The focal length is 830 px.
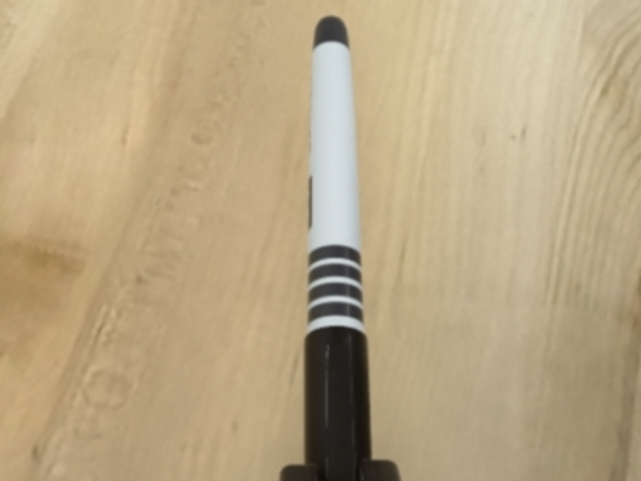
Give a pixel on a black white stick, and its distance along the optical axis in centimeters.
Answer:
(332, 85), 18.8 centimeters

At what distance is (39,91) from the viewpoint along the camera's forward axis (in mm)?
258

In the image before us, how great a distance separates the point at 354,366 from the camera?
15.2cm

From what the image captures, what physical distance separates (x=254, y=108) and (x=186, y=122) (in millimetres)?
22

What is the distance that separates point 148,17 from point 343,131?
0.12m

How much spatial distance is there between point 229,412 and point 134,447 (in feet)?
0.08

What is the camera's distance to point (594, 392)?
0.753 feet

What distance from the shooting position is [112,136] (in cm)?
25.3

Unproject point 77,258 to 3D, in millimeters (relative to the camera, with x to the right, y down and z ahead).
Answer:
(-68, 5, 234)

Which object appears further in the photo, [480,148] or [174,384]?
[480,148]

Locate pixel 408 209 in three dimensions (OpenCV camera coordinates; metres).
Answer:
(0.026, -0.009, 0.251)

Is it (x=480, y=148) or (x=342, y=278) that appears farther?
(x=480, y=148)

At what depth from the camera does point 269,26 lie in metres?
0.28

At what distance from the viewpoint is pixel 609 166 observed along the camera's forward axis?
10.41 inches

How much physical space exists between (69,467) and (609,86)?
8.07 inches

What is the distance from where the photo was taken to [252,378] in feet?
0.73

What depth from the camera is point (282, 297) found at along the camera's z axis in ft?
0.77
